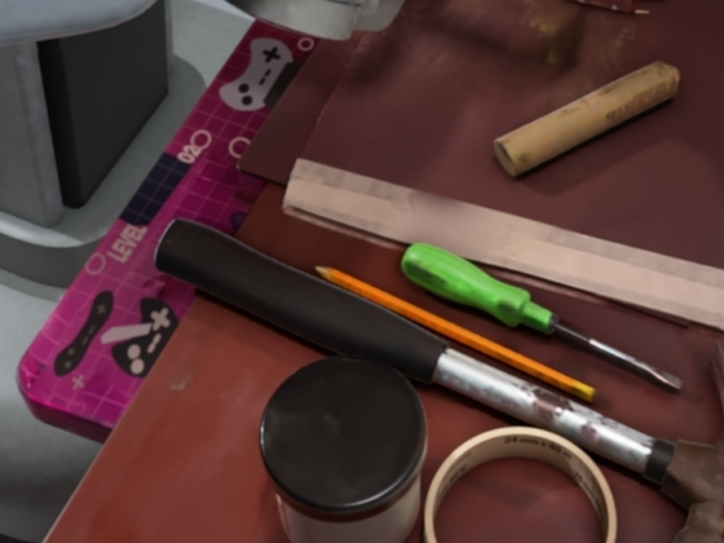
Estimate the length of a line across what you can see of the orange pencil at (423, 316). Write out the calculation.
Real span ≈ 16.5 cm
Edge pixels: (314, 266), (596, 397)
Span in the image = sqrt((596 - 314)^2 + (397 - 266)^2) = 311 px
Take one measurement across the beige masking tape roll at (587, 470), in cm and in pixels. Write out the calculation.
Real span ≈ 8.8 cm
Edge pixels: (424, 522), (616, 522)
Span in the image = 616 - 424 = 192 px
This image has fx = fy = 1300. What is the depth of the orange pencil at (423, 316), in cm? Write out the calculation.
Depth = focal length * real span / span in the image = 1300 * 16.5 / 311 = 69.0 cm
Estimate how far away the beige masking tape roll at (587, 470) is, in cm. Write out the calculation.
Depth = focal length * real span / span in the image = 1300 * 8.8 / 192 = 59.6 cm
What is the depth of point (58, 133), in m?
1.042
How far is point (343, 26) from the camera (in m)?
0.514
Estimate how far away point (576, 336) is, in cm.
67.5
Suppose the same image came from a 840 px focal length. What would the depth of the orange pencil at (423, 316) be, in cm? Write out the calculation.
Depth = focal length * real span / span in the image = 840 * 16.5 / 311 = 44.6 cm
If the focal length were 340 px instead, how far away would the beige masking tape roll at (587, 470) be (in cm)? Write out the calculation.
Depth = focal length * real span / span in the image = 340 * 8.8 / 192 = 15.6 cm
